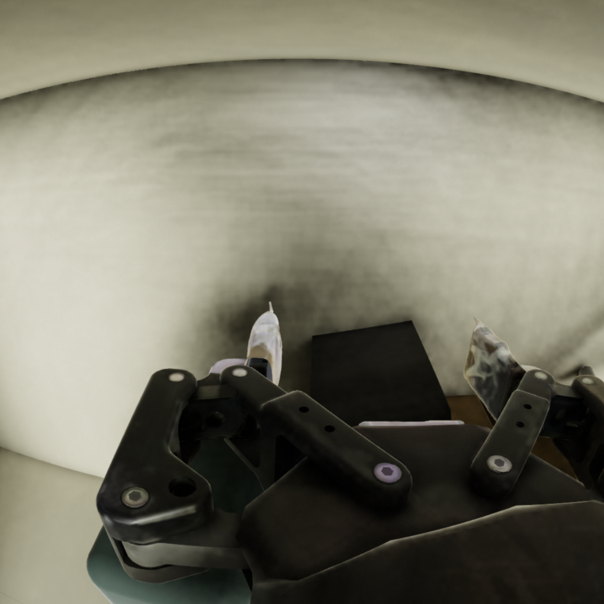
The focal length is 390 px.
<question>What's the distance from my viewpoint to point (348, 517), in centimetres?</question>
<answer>6.8 cm.</answer>
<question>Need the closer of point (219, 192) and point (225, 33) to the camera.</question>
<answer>Point (225, 33).</answer>
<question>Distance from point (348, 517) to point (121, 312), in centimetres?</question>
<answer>19.9 cm.</answer>
